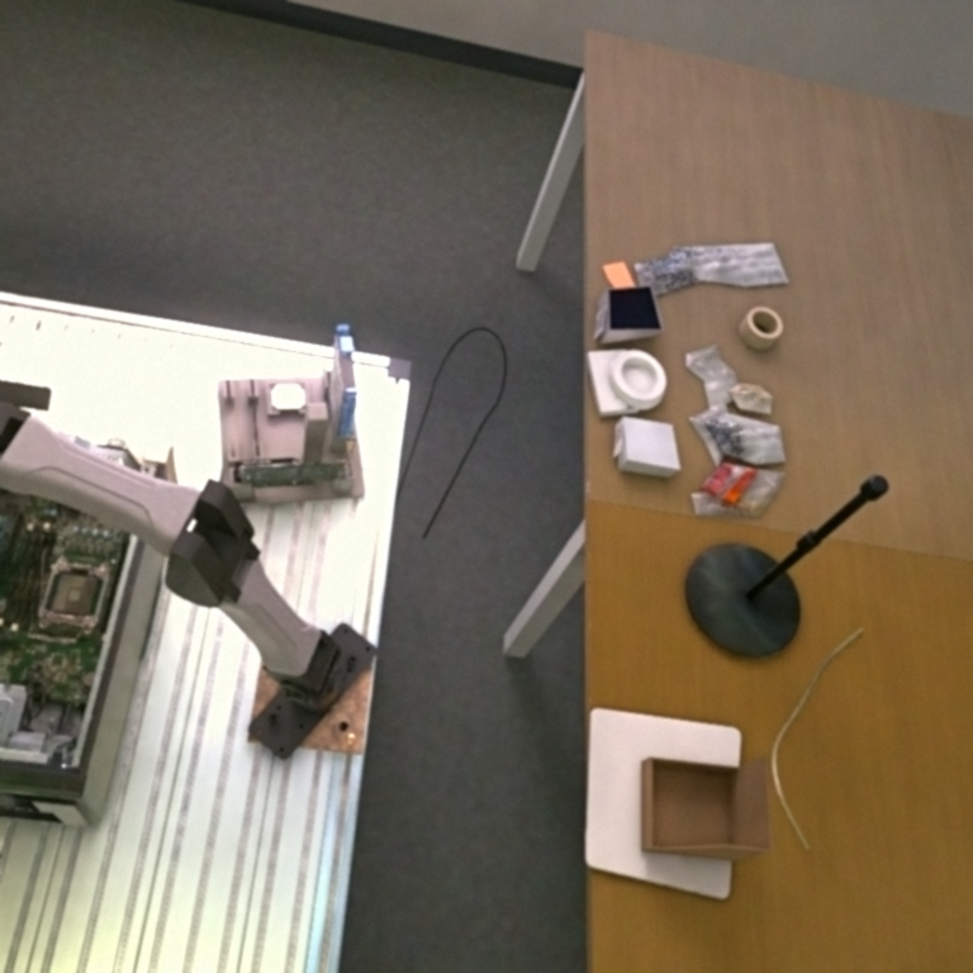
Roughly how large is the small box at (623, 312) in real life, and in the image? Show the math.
Physical size ≈ 11.9 cm
Edge pixels: (596, 317), (658, 308)
Size in the image = √((658 - 596)² + (317 - 308)²) = 63 px
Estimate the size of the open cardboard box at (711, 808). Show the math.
Physical size ≈ 18.3 cm
Edge pixels: (641, 809), (770, 808)
Size in the image = √((770 - 641)² + (809 - 808)²) = 129 px
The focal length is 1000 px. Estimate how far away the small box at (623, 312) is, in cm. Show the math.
Depth = focal length × physical size / size in the image = 1000 × 11.9 / 63 = 188.9 cm
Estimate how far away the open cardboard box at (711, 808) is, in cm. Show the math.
Depth = focal length × physical size / size in the image = 1000 × 18.3 / 129 = 141.9 cm
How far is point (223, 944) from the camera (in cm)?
123.5
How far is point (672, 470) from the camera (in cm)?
173.4
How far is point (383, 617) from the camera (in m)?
2.33
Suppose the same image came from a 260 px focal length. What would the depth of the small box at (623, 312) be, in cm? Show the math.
Depth = focal length × physical size / size in the image = 260 × 11.9 / 63 = 49.1 cm
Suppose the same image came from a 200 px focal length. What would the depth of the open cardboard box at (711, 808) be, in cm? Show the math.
Depth = focal length × physical size / size in the image = 200 × 18.3 / 129 = 28.4 cm
